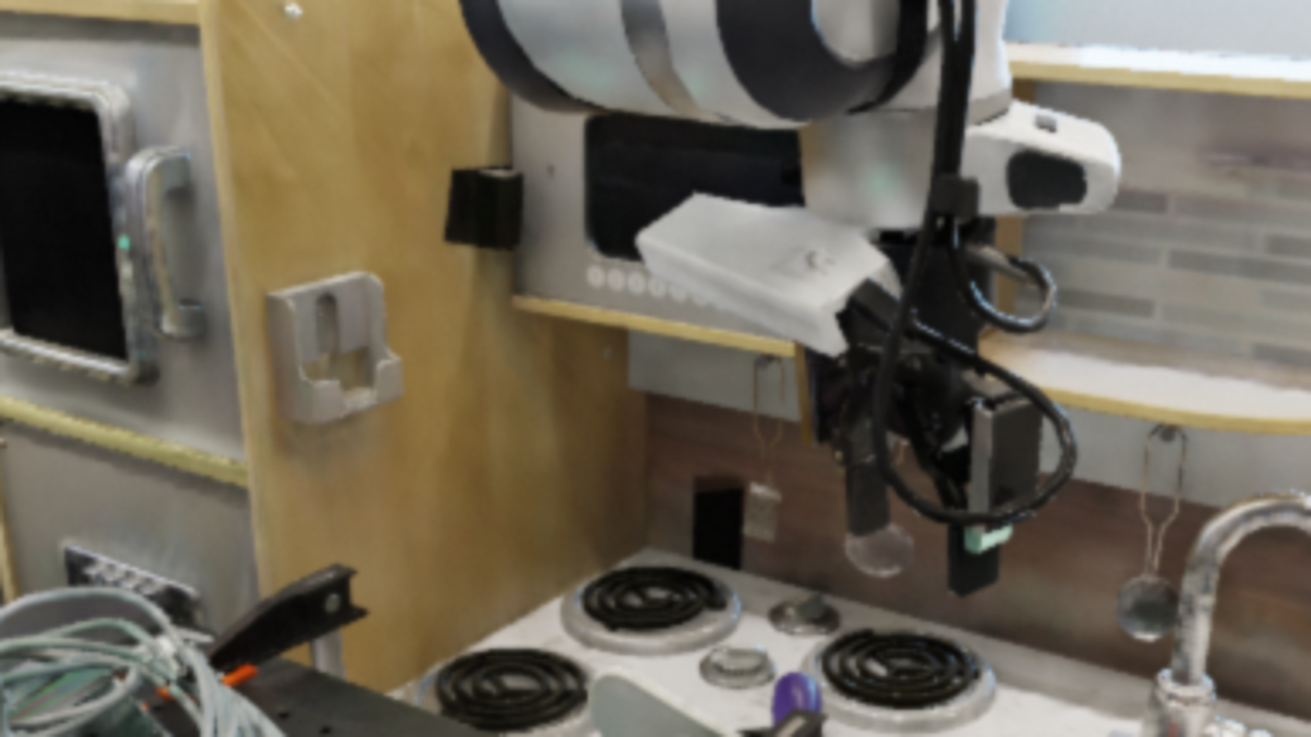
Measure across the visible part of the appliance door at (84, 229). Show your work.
Real size ≈ 24.2 cm
Opposite edges: (61, 14), (105, 423)
Size in pixels = √((105 − 61)² + (423 − 14)²) = 411 px
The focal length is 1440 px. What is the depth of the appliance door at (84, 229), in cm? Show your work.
Distance from the camera = focal length × real size / size in pixels = 1440 × 24.2 / 411 = 84.8 cm
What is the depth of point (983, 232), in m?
0.597
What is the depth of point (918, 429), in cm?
62.2
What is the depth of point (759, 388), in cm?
107.2
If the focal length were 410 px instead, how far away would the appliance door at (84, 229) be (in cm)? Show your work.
Distance from the camera = focal length × real size / size in pixels = 410 × 24.2 / 411 = 24.1 cm
